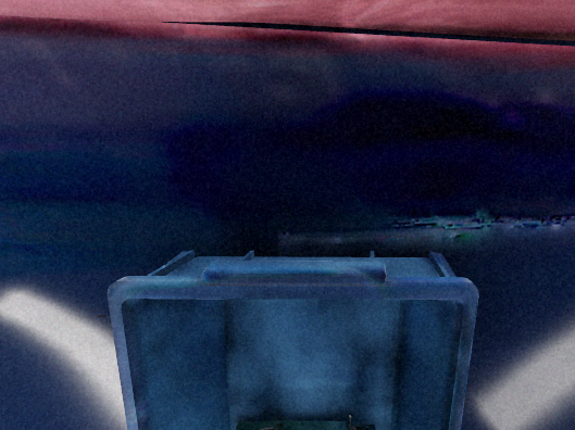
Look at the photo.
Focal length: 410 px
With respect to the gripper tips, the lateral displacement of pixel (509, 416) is 0.08 m right.
